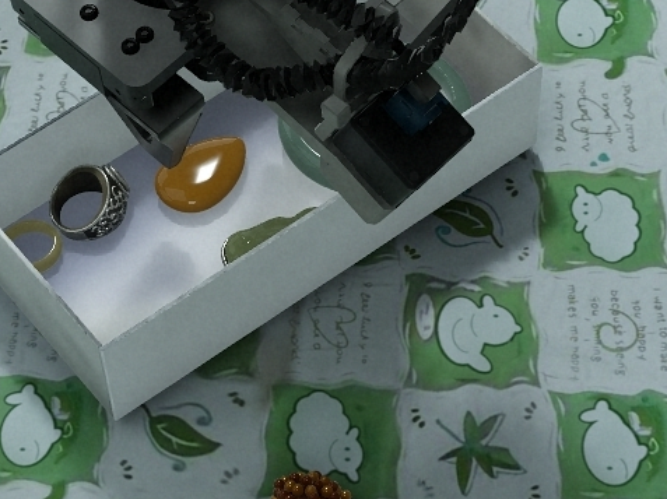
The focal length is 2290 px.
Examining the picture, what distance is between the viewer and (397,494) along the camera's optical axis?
758mm

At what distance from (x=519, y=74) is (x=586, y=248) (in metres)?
0.067

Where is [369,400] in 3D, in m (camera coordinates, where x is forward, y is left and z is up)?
(0.780, -0.012, -0.052)

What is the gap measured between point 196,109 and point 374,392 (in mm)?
123

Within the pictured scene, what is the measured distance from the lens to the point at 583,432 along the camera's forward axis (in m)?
0.767

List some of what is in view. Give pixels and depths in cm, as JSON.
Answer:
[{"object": "yellowish ring", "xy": [55, 255], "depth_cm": 81.1}, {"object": "orange amber pendant", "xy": [218, 171], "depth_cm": 82.3}, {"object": "silver ring", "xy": [109, 181], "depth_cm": 81.6}]

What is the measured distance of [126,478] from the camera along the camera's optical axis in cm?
76.8

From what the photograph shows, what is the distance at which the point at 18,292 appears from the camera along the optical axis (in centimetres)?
79.8

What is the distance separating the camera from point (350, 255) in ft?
2.645

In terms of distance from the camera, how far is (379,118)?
684 millimetres

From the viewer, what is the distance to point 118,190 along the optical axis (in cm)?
81.7

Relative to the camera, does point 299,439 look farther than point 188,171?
No

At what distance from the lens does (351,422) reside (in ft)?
2.544

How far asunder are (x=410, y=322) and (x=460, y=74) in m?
0.109

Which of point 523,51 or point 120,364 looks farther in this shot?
point 523,51

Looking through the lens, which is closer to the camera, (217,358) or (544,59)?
(217,358)

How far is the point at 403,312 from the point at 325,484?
0.263 feet

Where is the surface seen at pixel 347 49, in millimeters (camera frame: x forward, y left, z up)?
(665, -4, 58)
